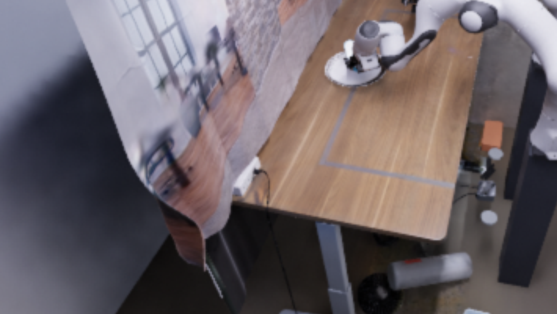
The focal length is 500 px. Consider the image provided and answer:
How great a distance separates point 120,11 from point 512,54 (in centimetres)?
211.0

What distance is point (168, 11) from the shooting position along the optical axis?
121.7 centimetres

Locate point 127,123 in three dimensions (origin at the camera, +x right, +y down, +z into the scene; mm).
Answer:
(-302, -74, 1148)

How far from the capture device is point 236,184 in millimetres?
1673

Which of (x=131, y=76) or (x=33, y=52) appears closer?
(x=131, y=76)

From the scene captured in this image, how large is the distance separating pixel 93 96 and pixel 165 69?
3.274 ft

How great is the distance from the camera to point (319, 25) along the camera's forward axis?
2.118 meters

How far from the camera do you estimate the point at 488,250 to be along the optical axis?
230.7cm

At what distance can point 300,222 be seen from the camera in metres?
2.660

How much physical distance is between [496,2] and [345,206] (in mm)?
781

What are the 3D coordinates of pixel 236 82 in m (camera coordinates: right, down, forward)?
(-0.114, -0.226, 1.550)

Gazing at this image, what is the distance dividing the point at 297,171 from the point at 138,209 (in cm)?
106.5

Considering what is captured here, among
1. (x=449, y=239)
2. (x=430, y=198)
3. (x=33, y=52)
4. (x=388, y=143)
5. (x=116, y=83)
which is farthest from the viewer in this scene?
(x=449, y=239)

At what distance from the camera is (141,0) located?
1.132m

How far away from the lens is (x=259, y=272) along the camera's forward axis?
2.506 meters

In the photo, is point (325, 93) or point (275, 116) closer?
point (275, 116)

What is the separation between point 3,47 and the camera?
5.819 feet
